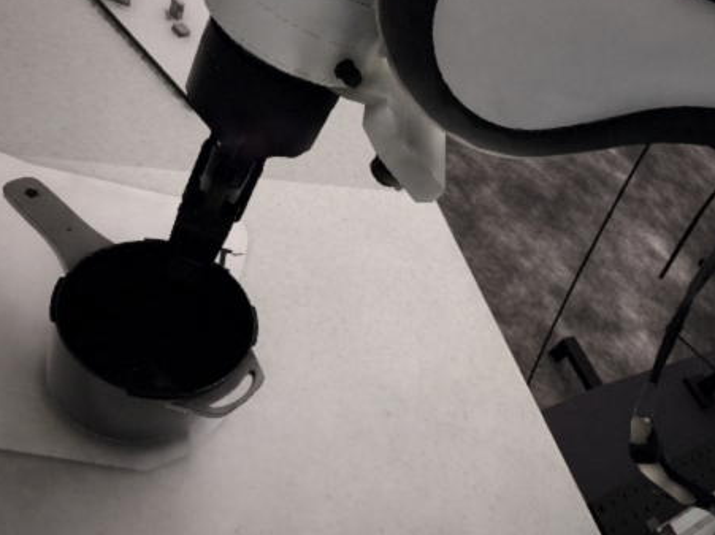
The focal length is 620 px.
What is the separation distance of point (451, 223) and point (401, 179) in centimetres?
193.3

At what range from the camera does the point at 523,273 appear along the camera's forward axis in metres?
2.23

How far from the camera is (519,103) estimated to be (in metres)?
0.19

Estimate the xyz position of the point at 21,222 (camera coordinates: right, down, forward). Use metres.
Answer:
(-0.239, -0.033, 0.491)

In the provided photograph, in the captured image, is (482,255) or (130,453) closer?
(130,453)

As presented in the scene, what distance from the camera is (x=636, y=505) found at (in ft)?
2.46

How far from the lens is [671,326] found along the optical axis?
383 millimetres

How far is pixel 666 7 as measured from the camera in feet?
0.56

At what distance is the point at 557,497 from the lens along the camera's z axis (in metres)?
0.54

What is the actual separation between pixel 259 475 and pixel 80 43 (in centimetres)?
45.3

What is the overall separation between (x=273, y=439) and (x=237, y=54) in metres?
0.28

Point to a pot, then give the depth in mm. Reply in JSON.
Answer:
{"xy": [135, 387], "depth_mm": 445}

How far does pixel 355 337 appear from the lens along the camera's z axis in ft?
1.83

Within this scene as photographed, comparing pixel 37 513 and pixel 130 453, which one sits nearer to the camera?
pixel 37 513

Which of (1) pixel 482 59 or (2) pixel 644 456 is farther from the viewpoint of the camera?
(2) pixel 644 456

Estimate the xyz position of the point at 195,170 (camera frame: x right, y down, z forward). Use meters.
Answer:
(-0.090, -0.056, 0.371)

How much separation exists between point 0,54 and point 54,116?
0.254ft

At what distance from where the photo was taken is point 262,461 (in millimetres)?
453
